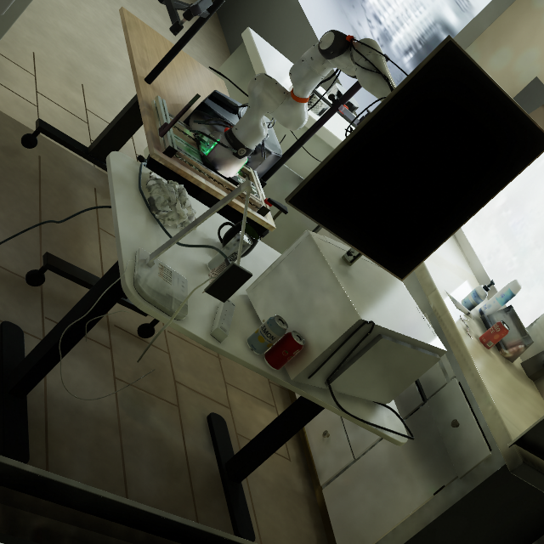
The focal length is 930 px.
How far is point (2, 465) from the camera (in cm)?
267.1
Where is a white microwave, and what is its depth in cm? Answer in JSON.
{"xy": [382, 365], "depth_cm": 295.0}
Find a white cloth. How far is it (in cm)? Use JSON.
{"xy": [161, 201], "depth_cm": 292.4}
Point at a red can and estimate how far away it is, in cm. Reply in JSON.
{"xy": [289, 342], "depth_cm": 275.1}
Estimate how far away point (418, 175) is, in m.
2.421
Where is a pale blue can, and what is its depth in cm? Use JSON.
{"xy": [263, 343], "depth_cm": 275.6}
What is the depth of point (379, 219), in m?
2.480
